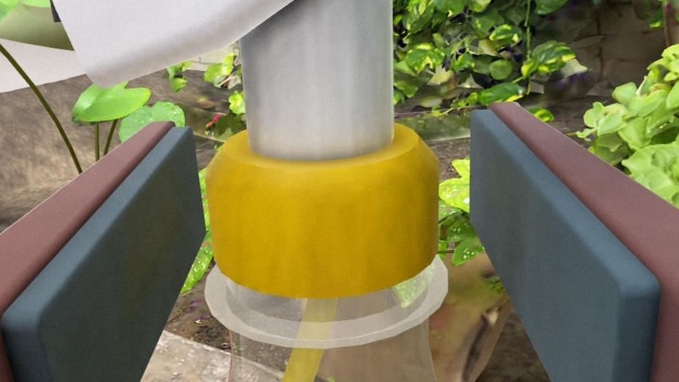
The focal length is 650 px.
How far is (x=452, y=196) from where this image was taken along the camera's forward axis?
56.1 centimetres

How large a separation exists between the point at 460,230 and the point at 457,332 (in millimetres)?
143

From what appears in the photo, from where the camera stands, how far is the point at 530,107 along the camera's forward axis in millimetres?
1886

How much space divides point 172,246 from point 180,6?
0.039 meters

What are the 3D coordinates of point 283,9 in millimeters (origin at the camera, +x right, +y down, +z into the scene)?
(-6, -19, 66)

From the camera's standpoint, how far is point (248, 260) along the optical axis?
73 mm

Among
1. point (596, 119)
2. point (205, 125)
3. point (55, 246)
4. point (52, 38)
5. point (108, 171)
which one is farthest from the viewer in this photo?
point (205, 125)

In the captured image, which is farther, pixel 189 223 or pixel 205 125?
pixel 205 125

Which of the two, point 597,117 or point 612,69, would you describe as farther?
point 612,69

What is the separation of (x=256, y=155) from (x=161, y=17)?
0.019 m

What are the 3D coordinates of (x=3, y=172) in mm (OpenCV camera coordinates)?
(-895, -48, 1728)

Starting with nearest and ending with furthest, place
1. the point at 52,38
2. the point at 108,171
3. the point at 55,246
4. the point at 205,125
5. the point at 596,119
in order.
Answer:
the point at 55,246 → the point at 108,171 → the point at 596,119 → the point at 52,38 → the point at 205,125

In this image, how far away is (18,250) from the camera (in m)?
0.060

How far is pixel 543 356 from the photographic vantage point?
7.2 centimetres

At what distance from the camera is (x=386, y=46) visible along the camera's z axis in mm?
72

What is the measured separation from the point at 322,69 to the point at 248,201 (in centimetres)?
1.6

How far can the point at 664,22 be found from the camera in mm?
949

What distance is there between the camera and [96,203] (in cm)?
7.2

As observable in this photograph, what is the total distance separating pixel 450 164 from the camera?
1.535 metres

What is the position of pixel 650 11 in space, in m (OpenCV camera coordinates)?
(0.849, -0.489, 1.774)

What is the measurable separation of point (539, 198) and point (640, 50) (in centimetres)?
197.0

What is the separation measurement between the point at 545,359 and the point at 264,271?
3.2 cm

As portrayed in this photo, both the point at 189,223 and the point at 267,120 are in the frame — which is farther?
the point at 189,223
